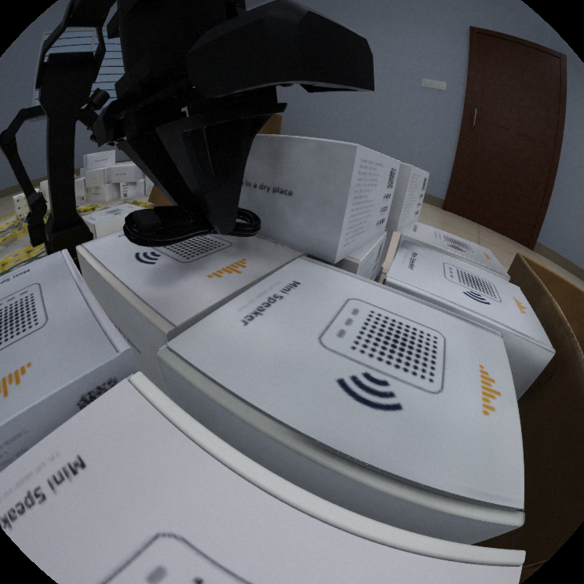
depth of the spot at pixel column 494, row 458
The camera is 61 millimetres from the spot at pixel column 494, row 458.
Is the spot at pixel column 296, row 472 at a shallower depth than the black coiled cable at column 151, row 225?
yes
What distance is the spot at pixel column 301, row 180 from the camera at?
About 174 millimetres.
Is the spot at pixel column 541, row 358 or the spot at pixel column 420, row 449 the nearer one?
That's the spot at pixel column 420, row 449.
Quick check: how far is the spot at pixel column 541, row 358 from the black coiled cable at column 151, row 225?
About 275 millimetres, straight-line.
Give the 3D distance separating the spot at pixel column 301, row 180 and the spot at pixel column 296, row 472.
Somewhere around 175 millimetres.
What's the depth of the spot at pixel column 73, row 251 in this frame?
I'd estimate 289 millimetres.
Let me know the depth of the spot at pixel column 251, row 288.
143 millimetres or so.
